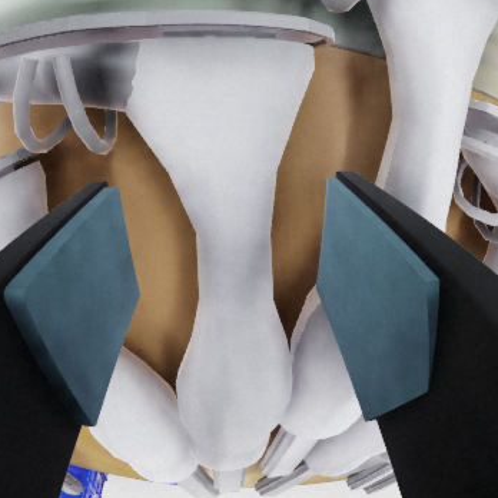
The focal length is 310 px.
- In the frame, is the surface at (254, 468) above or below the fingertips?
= Below
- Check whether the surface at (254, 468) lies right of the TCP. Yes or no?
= Yes
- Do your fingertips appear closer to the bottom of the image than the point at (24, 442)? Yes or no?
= No
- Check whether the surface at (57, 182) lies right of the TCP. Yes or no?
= No
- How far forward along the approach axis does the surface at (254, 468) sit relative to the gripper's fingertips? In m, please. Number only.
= 0.029
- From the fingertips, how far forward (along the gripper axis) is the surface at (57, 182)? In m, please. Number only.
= 0.030
